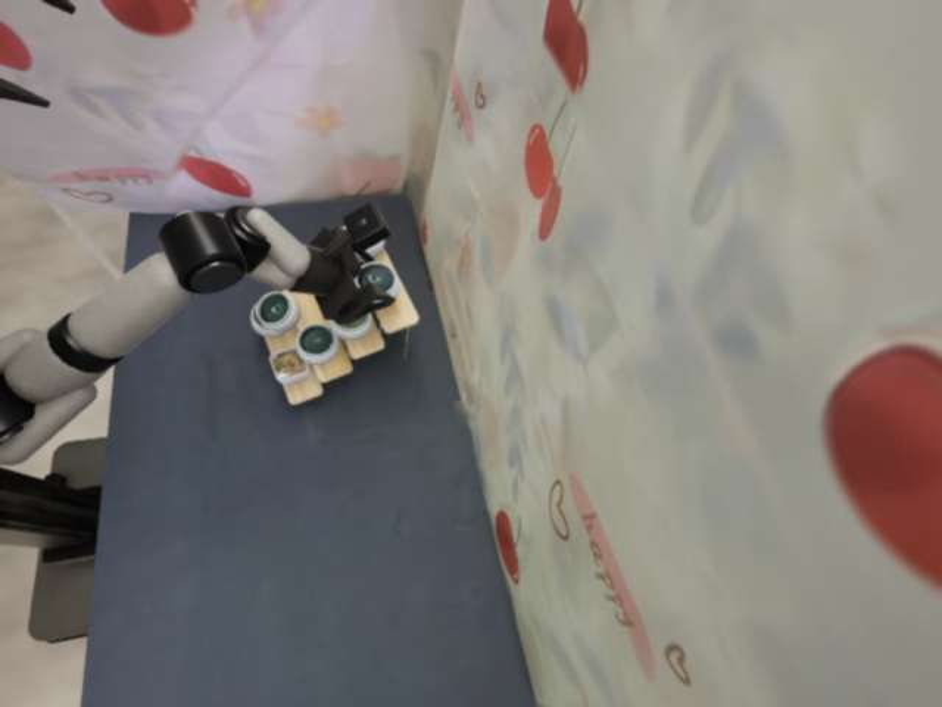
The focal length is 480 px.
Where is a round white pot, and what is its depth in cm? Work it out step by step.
Position in the image: (312, 340)
Edges: (301, 329), (331, 359)
Size in the image = sqrt((331 - 301)**2 + (359 - 329)**2) = 42 px
True size ~ 6.6 cm
Depth = focal length * true size / size in the image = 480 * 6.6 / 42 = 75.4 cm
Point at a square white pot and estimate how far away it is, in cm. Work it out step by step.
Position in the image: (290, 366)
Edges: (284, 350), (295, 384)
Size in the image = sqrt((295 - 284)**2 + (384 - 350)**2) = 36 px
True size ~ 5.7 cm
Depth = focal length * true size / size in the image = 480 * 5.7 / 36 = 76.0 cm
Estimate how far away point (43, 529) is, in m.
0.930
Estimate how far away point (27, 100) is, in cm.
43.7
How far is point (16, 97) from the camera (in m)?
0.435
